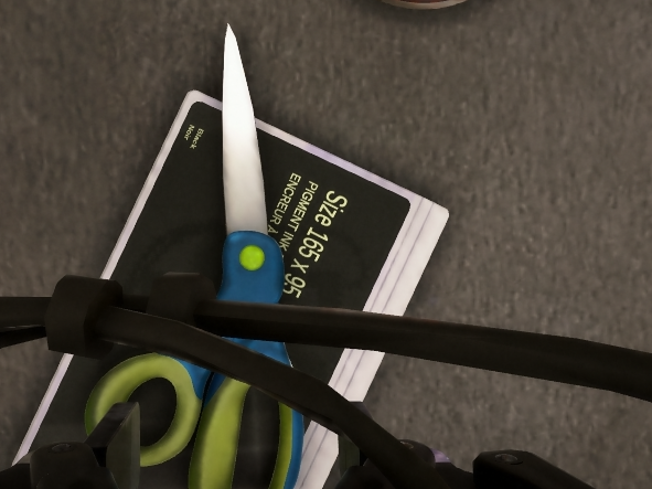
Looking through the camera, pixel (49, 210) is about twenty-eight centimetres away.
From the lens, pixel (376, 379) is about thirty-one centimetres away.
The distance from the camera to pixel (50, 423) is twenty-seven centimetres.
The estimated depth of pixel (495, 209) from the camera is thirty-one centimetres.
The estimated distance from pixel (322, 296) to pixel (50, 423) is twelve centimetres.
